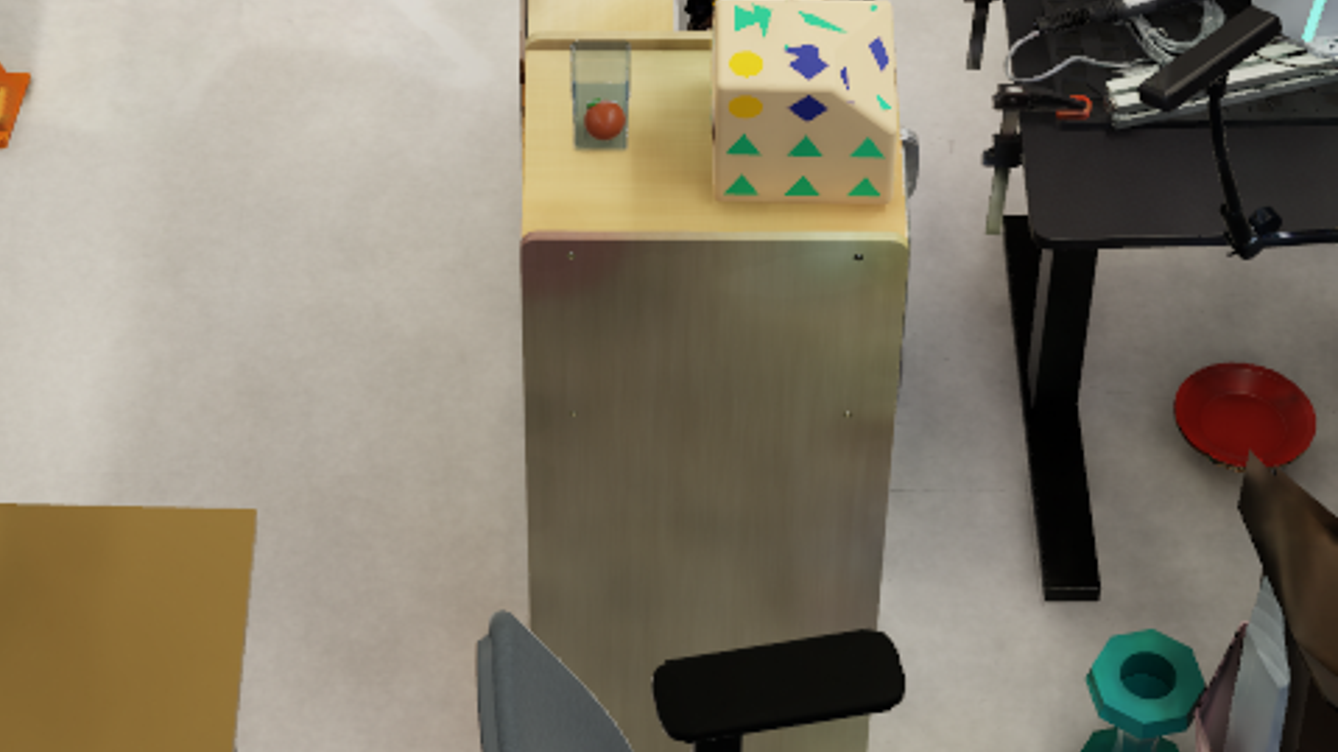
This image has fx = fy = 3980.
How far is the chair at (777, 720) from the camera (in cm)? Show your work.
Actual span: about 22.9 cm
Opposite edges: (673, 738), (901, 700)
Span in the image = sqrt((901 - 673)^2 + (738 - 700)^2) = 231 px
Distance from the camera = focal length * actual span / span in the image = 3980 * 22.9 / 231 = 394.6 cm
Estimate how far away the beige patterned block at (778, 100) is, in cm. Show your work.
Actual span: about 18.9 cm
Opposite edges: (712, 100), (895, 100)
Span in the image = 895 - 712 = 183 px
Distance from the camera = focal length * actual span / span in the image = 3980 * 18.9 / 183 = 411.0 cm
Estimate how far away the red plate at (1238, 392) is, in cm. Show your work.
Actual span: about 17.5 cm
Opposite edges: (1175, 415), (1314, 415)
Span in the image = 1314 - 1175 = 139 px
Distance from the camera = focal length * actual span / span in the image = 3980 * 17.5 / 139 = 501.1 cm
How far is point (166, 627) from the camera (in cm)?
375.6
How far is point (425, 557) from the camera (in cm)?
492.7
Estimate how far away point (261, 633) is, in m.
4.856
